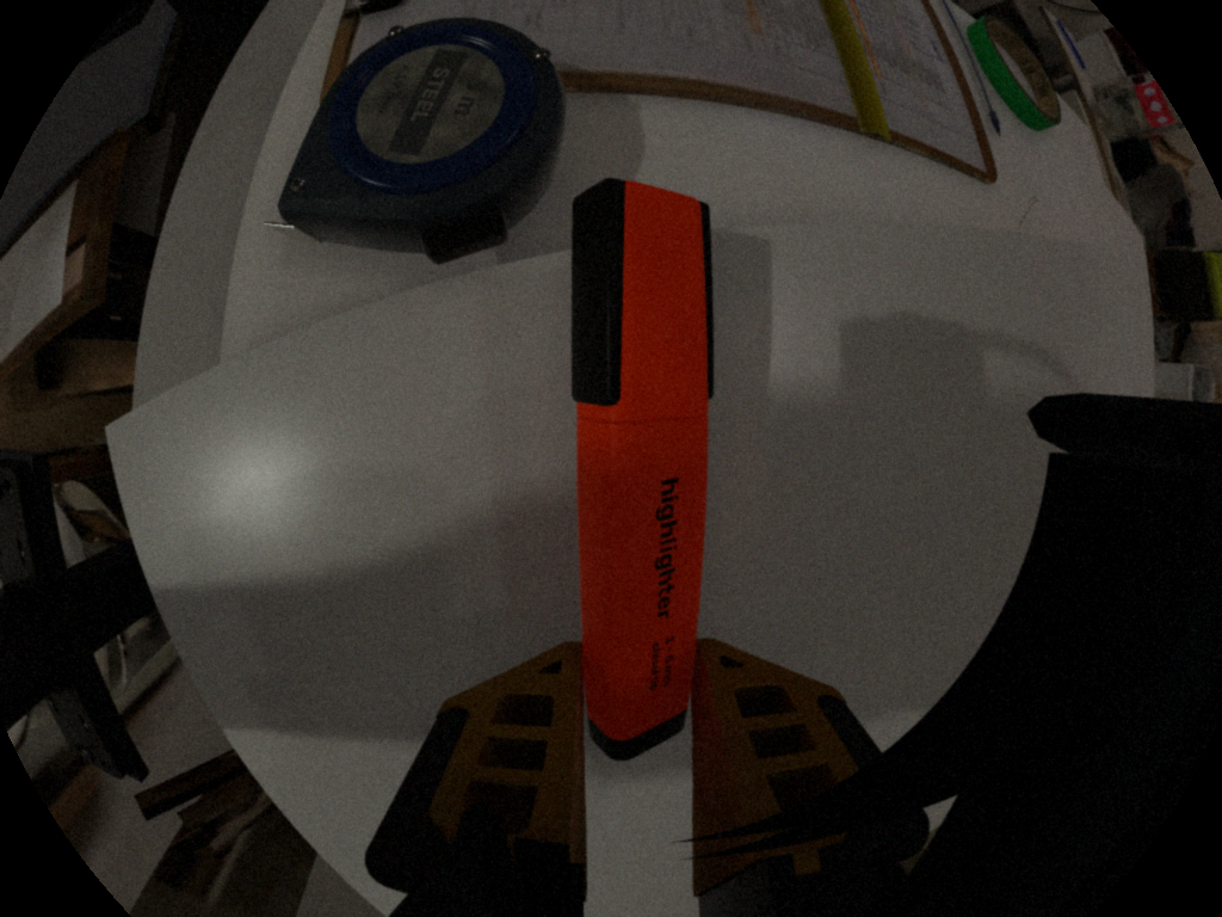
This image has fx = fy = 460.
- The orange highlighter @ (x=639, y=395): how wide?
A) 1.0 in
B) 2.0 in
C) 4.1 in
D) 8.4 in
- A
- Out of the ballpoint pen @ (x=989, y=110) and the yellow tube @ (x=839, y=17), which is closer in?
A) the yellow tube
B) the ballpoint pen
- A
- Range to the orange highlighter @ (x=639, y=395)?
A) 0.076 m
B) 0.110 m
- A
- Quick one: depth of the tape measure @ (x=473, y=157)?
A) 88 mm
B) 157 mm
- A
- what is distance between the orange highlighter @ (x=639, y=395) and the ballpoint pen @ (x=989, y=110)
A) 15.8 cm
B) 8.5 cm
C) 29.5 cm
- C
